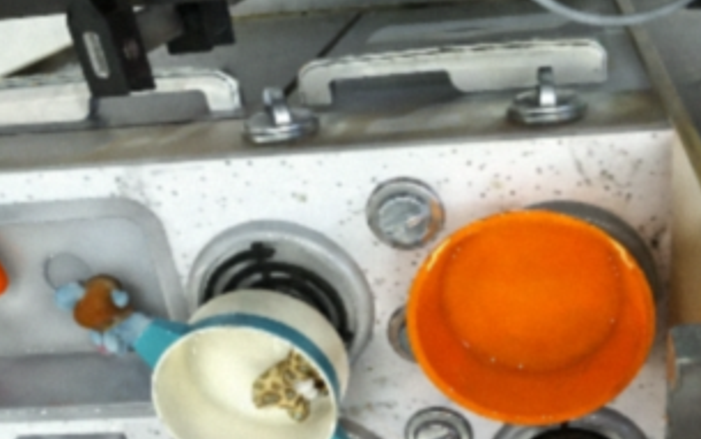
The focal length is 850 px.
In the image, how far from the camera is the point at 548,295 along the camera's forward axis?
562 millimetres

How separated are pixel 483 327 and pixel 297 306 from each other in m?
0.128

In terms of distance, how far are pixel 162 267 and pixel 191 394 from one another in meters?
0.093

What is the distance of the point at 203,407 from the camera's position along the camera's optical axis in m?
0.634

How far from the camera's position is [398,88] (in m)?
0.720

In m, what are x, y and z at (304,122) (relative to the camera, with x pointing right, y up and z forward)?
(-0.030, 0.066, 0.612)

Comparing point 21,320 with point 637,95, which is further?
point 21,320

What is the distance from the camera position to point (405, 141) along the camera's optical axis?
22.73 inches

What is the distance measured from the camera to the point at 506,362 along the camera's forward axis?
0.592 metres

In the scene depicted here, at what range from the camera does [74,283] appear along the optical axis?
713mm

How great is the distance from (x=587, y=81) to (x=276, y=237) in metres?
0.265

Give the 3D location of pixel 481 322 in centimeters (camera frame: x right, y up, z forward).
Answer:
(9.1, -7.2, 58.2)

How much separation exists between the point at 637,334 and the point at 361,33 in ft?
1.764

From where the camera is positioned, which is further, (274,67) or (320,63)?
(274,67)

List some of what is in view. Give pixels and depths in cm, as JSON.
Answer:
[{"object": "cream pot", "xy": [212, 396], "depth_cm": 64.6}, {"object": "orange bowl", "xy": [532, 313], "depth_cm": 57.0}]

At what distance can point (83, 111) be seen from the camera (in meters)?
0.744

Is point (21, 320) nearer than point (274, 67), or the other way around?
point (21, 320)

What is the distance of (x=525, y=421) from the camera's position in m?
0.560
